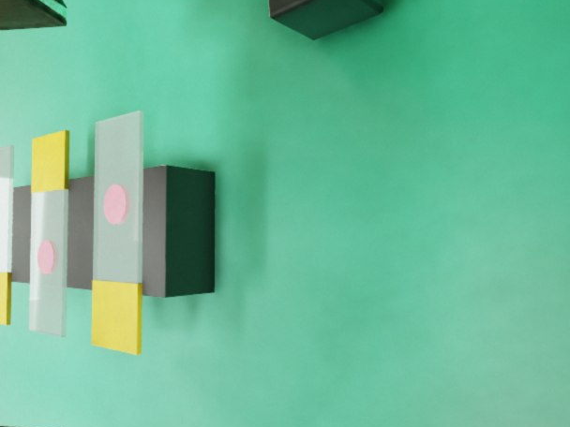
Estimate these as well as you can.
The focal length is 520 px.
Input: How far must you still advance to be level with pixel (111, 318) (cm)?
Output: 1
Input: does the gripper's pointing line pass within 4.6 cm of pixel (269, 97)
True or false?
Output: false
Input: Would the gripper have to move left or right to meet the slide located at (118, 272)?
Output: right
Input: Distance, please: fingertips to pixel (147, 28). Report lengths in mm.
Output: 86
